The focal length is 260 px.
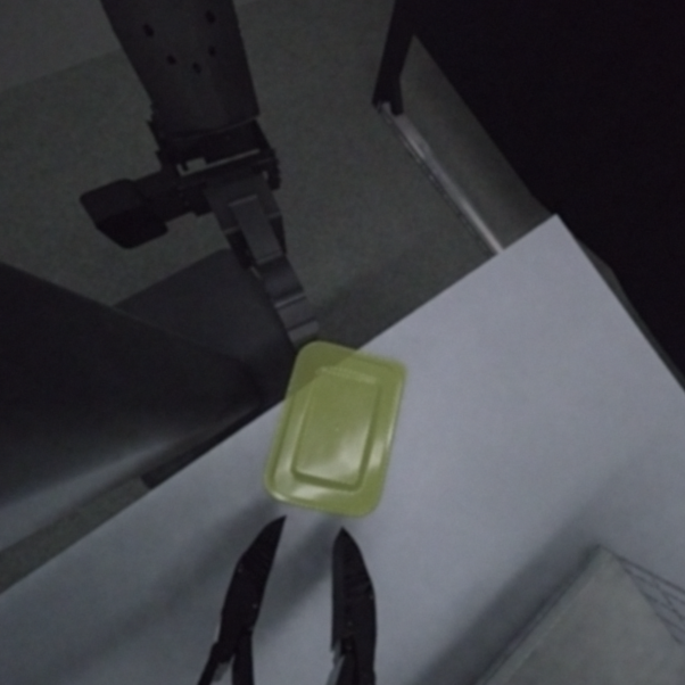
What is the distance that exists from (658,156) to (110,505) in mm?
1741

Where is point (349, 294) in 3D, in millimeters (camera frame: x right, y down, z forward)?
(25, -173, 952)

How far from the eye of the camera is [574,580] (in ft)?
0.821

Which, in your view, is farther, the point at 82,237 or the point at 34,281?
the point at 82,237

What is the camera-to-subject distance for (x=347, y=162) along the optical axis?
1.046 metres

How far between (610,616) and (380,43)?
1825 millimetres

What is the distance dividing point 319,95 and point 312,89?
36mm

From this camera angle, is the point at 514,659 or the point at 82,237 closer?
the point at 514,659

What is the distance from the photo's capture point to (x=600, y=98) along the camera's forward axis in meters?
0.686

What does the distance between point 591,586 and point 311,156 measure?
4.218 feet

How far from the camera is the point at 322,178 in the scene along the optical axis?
101.8 centimetres

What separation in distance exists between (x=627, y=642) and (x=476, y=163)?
141.6 cm

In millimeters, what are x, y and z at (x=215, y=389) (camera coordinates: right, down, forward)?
(-160, 60, 324)

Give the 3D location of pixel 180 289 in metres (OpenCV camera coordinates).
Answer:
(-0.396, -0.127, 0.634)

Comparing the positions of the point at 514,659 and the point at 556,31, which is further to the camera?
the point at 556,31

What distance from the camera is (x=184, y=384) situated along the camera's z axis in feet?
0.827

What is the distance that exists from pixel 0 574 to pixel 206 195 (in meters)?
1.182

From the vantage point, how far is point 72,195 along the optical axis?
87.2 cm

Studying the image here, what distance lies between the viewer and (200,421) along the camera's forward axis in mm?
267

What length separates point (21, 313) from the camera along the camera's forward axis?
129mm

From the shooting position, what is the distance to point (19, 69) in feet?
3.040

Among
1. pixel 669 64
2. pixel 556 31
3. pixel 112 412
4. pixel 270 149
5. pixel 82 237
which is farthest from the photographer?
pixel 82 237

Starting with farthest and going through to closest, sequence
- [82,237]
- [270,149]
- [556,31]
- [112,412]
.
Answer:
[82,237] → [556,31] → [270,149] → [112,412]
